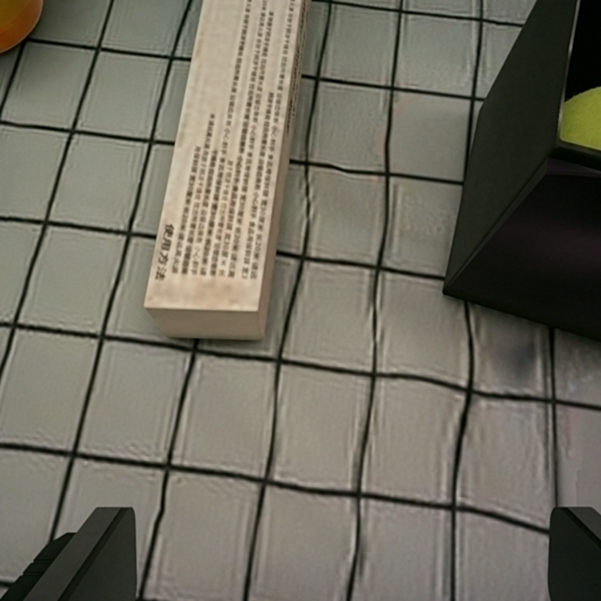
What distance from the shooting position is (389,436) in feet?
0.784

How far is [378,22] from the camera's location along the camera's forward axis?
0.305 metres

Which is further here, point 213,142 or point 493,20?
point 493,20

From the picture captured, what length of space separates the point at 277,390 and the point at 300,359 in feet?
0.052

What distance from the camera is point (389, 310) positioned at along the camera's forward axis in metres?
0.256

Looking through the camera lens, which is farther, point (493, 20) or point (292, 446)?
point (493, 20)

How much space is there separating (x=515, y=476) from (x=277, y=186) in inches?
5.79

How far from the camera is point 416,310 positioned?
0.256m

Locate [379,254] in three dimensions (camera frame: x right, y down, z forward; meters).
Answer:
(0.035, -0.020, 0.264)

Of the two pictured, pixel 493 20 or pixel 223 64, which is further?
pixel 493 20

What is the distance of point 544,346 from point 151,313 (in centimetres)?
16.1

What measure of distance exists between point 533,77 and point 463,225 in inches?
2.62

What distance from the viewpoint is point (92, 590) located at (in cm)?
9.8

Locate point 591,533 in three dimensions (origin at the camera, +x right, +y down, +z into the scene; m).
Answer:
(0.053, 0.042, 0.108)

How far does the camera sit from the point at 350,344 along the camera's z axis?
251 mm

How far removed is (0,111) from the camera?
0.936 ft

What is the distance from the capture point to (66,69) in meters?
0.293
